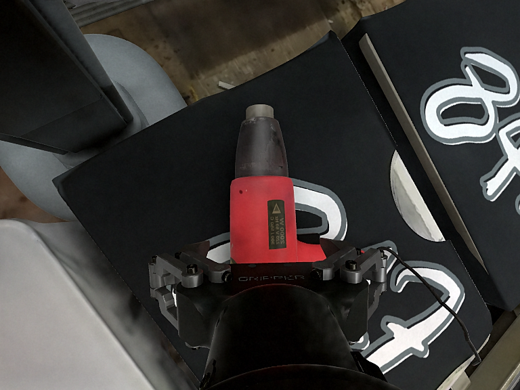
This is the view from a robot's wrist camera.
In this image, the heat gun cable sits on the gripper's right.
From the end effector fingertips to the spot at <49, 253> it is 22.3cm.
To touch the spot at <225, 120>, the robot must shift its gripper 4.6cm to the left, 12.5cm up and 8.8cm forward.
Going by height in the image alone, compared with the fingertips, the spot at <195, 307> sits lower.
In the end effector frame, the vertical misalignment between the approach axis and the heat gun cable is 10.8cm down.
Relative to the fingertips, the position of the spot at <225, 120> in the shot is higher.
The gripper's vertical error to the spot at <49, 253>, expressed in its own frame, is 2.1cm down.
